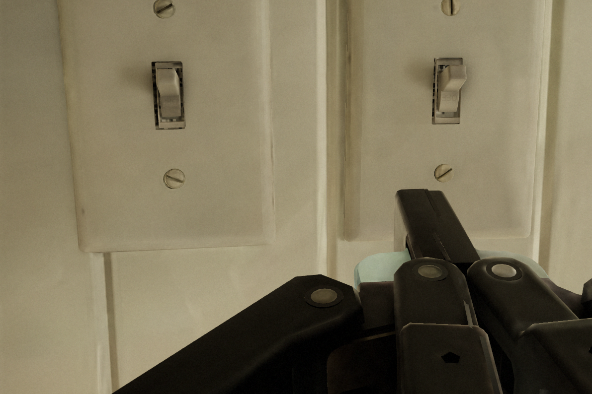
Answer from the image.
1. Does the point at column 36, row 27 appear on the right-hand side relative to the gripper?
No
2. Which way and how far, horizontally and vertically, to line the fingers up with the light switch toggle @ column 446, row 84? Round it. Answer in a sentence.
That's 3 centimeters to the right and 1 centimeter up.
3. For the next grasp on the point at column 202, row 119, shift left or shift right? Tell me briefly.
Left for the point at column 202, row 119.
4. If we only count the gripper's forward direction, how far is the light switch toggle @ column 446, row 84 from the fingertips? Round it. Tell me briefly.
10 centimeters along the approach axis.
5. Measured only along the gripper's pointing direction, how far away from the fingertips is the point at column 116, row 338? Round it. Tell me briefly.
9 centimeters ahead.
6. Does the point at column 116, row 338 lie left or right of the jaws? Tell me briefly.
Left, no doubt.
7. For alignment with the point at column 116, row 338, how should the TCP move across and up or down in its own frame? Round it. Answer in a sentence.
The in-plane displacement from the gripper axis to the point at column 116, row 338 amounts to 9 centimeters to the left and 9 centimeters down.
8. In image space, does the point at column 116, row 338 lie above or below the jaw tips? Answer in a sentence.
The point at column 116, row 338 appears below the jaw tips in the picture.
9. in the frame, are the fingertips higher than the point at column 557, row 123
No.
